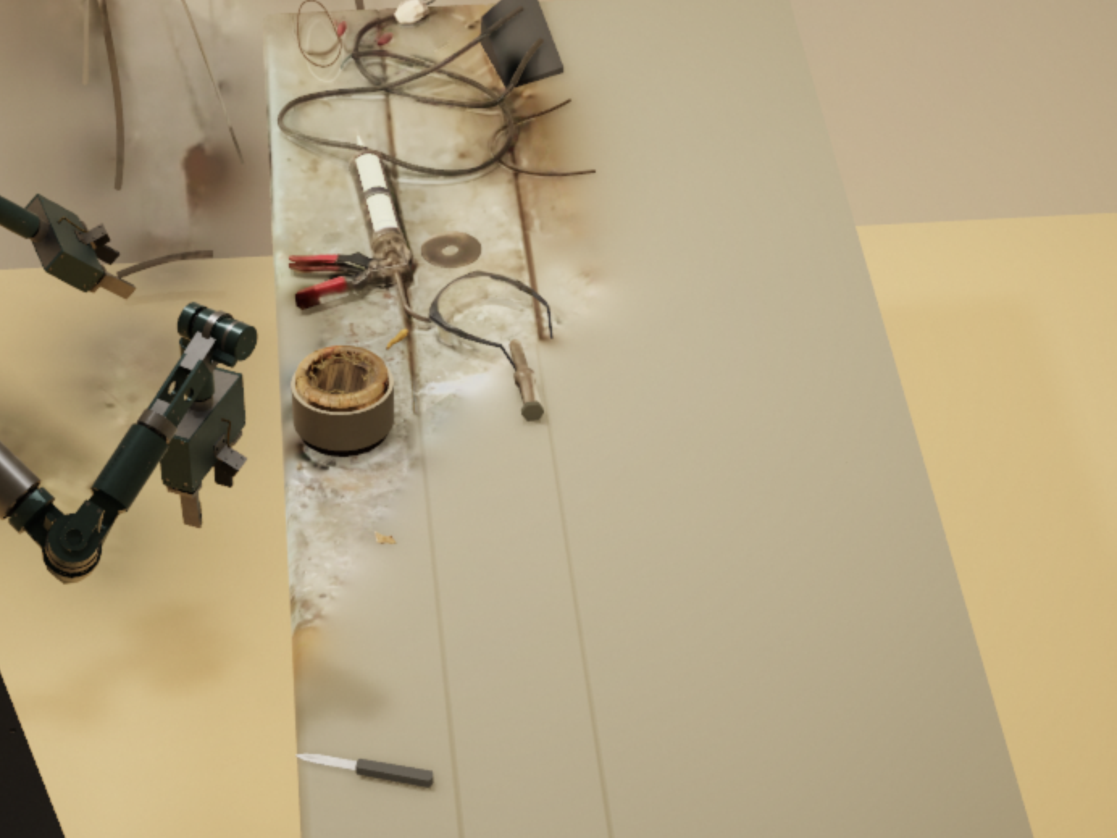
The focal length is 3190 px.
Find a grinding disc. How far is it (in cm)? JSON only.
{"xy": [457, 260], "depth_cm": 476.0}
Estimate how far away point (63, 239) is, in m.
4.759
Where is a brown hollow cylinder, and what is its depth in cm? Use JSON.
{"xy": [341, 423], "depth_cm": 435.5}
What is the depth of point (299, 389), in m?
4.370
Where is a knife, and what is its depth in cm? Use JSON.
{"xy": [393, 774], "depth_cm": 391.5}
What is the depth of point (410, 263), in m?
4.711
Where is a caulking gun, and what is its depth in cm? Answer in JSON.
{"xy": [375, 273], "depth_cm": 468.4}
